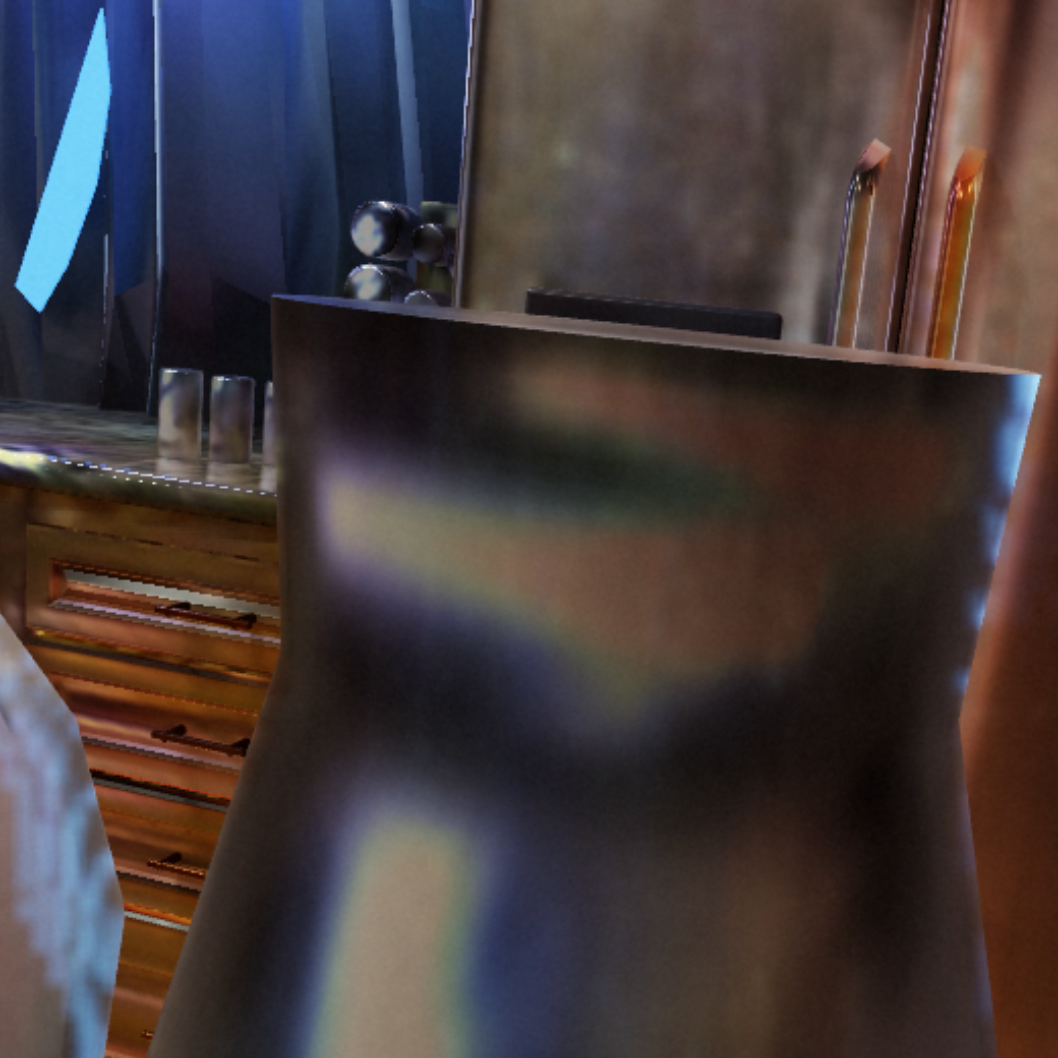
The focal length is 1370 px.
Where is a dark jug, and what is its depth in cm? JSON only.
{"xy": [584, 867], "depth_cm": 10.7}
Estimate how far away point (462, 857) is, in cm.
10.9
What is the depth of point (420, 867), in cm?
11.0
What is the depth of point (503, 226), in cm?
117.2
